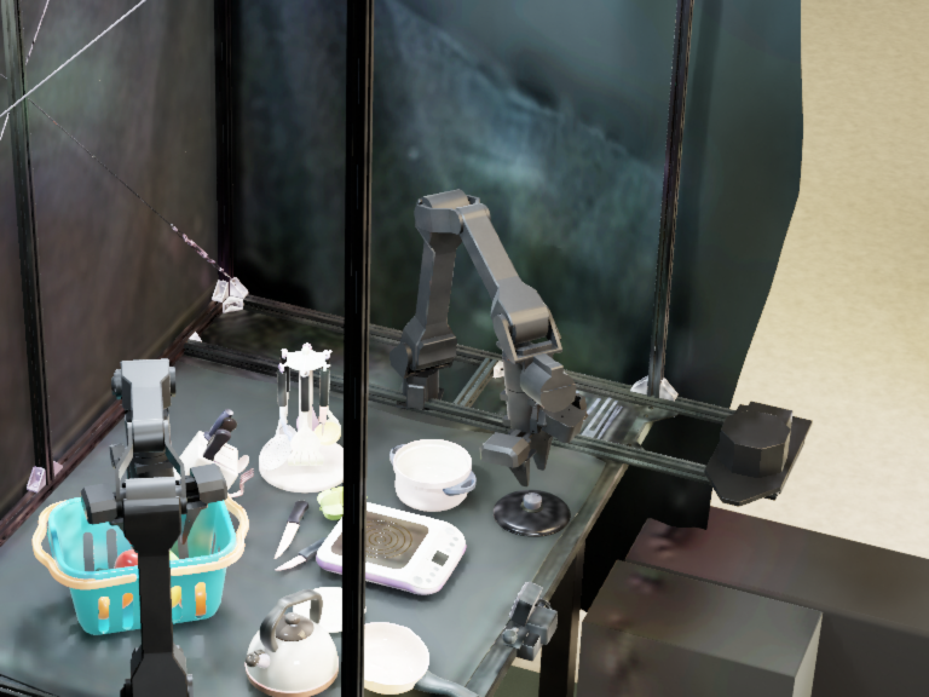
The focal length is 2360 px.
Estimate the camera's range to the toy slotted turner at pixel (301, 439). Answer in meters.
3.46 meters
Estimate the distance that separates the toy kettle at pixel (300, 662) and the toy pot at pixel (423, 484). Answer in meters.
0.43 meters
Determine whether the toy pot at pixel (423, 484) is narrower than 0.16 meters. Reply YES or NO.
YES
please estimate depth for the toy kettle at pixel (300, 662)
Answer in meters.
3.07 meters
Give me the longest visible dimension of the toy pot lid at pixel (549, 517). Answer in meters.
0.11 meters
